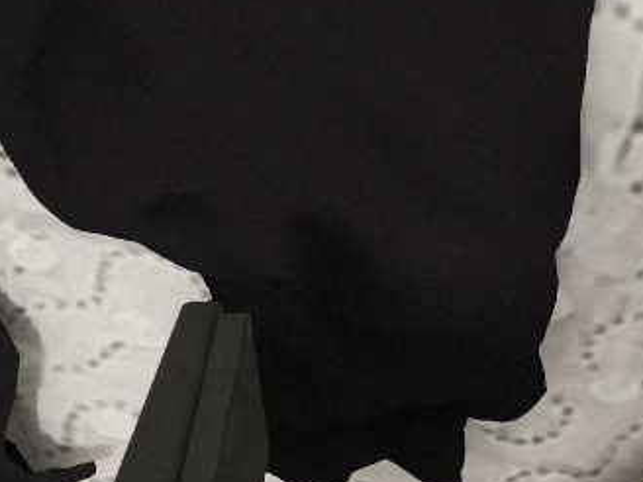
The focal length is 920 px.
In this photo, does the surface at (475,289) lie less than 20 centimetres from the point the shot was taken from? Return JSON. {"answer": true}
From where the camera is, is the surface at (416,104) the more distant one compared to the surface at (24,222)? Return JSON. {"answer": false}
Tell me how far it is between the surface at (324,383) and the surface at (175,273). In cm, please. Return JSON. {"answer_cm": 3.3}
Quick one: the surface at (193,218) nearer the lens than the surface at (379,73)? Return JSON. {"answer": false}
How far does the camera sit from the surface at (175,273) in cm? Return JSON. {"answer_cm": 16.4}
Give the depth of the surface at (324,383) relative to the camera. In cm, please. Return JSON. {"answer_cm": 15.7}
